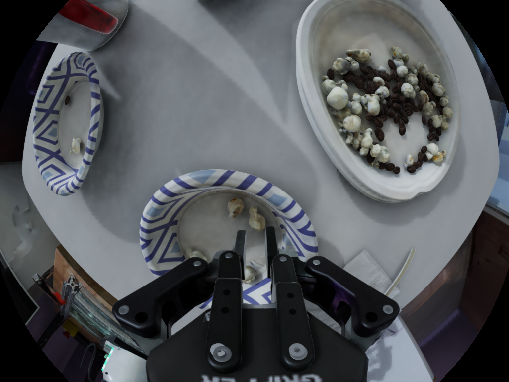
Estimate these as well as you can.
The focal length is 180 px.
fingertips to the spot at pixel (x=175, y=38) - 188 mm.
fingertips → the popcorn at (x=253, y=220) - 15 mm.
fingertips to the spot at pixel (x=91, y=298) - 418 mm.
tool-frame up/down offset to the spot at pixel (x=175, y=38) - 174 mm up.
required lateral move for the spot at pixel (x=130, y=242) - Left.
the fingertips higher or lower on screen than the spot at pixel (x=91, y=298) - Higher.
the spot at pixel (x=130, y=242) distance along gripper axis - 22 mm.
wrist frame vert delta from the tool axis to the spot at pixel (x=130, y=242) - 30 mm down.
